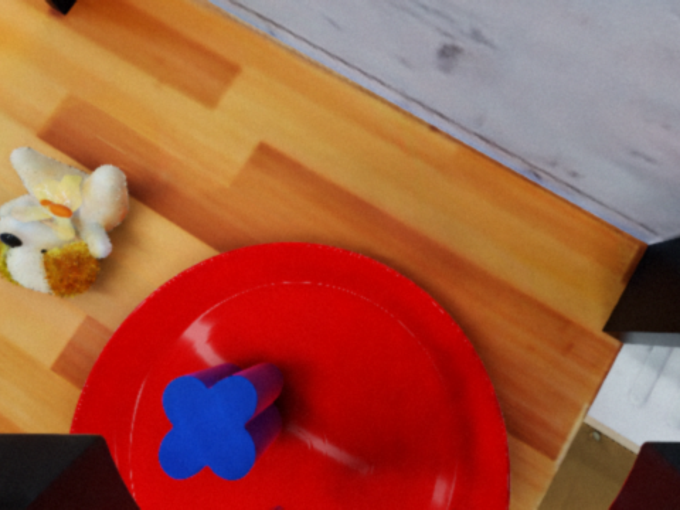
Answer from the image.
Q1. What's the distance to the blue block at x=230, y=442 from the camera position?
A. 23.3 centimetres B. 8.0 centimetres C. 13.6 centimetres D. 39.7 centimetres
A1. C. 13.6 centimetres

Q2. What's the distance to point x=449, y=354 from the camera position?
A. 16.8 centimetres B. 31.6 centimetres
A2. A. 16.8 centimetres

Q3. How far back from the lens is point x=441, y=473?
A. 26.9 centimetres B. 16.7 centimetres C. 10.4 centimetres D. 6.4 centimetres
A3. B. 16.7 centimetres

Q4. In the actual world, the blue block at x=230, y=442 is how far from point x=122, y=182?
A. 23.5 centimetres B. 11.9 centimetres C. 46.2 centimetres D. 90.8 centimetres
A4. B. 11.9 centimetres

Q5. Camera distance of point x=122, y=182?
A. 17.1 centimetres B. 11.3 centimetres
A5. A. 17.1 centimetres

